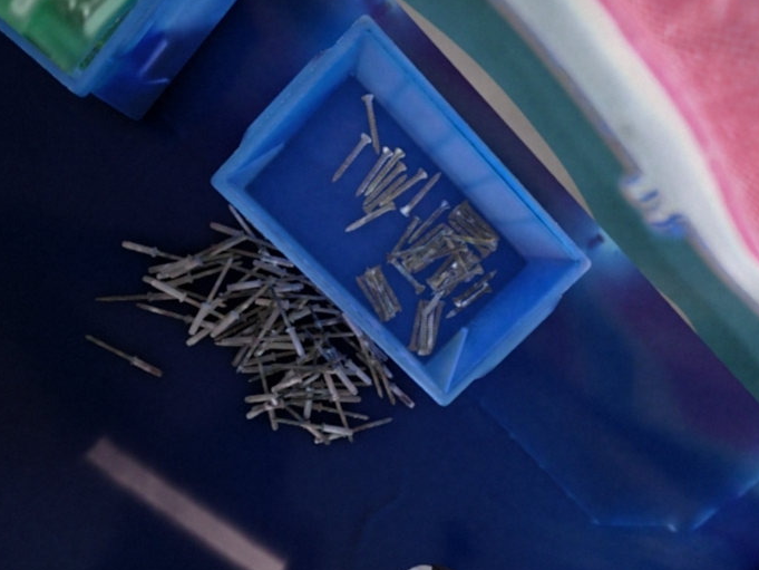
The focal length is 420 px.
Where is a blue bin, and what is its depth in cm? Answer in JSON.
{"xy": [292, 133], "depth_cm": 21.5}
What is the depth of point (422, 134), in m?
0.209
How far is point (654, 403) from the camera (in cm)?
25.3
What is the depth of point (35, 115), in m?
0.215
